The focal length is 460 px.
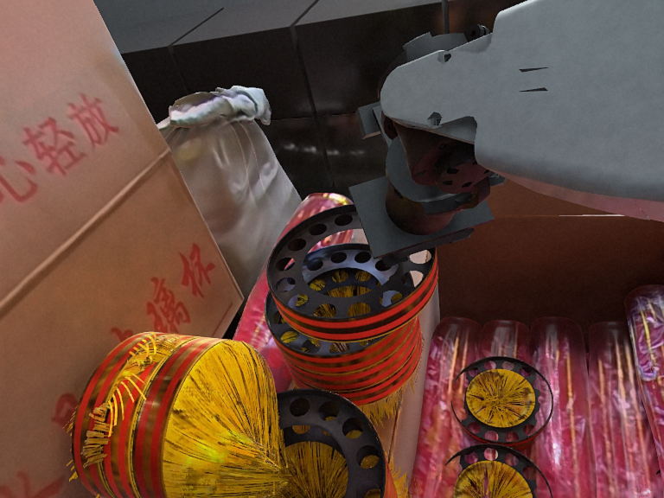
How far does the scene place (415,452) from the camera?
73.5cm

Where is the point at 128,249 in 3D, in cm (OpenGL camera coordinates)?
(-23.2, 0.0, -52.0)

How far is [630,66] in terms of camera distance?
6.42 inches

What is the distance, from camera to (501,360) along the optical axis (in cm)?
81.3

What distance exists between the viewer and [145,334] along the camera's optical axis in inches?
18.73

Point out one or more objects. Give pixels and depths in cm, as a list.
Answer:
- black holed ring (331,221): 50.2 cm

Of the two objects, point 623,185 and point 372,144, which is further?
point 372,144

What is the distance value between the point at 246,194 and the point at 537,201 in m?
0.498

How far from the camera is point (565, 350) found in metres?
0.781

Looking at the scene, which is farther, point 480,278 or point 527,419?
point 480,278

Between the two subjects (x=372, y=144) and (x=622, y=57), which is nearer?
(x=622, y=57)

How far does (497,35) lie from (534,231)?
667mm

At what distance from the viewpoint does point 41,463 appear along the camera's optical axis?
42.9 cm

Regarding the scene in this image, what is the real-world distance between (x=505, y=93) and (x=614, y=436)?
0.671 meters

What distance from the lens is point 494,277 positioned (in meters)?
0.889

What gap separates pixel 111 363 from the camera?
1.403ft

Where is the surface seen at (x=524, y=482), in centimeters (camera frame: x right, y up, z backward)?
(27.4, -33.3, -64.9)

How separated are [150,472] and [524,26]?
1.330ft
